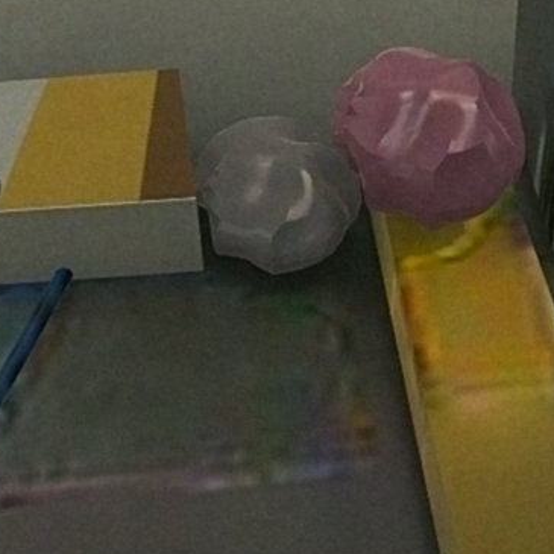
The camera sees point (173, 152) at a depth of 47 centimetres.
The photo places the pink crumpled ball at (399, 102) at a depth of 43 centimetres.
The pink crumpled ball at (399, 102) and the grey crumpled ball at (275, 216) are 6 centimetres apart.
